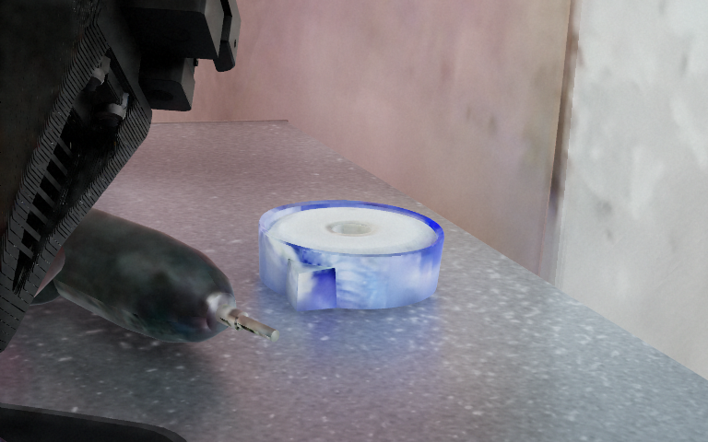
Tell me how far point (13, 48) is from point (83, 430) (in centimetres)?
14.0

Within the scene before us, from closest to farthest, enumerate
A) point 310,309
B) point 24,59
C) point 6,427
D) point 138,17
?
point 24,59 → point 138,17 → point 6,427 → point 310,309

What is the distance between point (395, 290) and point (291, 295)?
49mm

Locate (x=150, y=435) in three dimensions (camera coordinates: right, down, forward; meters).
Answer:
(-0.060, 0.064, 0.324)

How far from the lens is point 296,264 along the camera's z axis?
509 mm

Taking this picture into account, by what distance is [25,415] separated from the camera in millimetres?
332

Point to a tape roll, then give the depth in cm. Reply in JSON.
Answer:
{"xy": [354, 238], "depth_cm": 53.0}

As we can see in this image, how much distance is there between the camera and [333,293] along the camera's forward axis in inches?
20.08

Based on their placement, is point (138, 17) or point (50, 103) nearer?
point (50, 103)

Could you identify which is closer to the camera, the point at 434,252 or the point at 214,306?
the point at 214,306

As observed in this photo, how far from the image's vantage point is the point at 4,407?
33.4 centimetres

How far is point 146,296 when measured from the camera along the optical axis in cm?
43.8

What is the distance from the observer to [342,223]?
55.5 cm

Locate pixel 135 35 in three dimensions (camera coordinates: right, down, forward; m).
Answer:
(-0.053, -0.045, 0.267)

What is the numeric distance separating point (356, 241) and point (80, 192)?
267 mm

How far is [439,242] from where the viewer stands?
529mm

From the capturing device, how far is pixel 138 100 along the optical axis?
0.900 feet
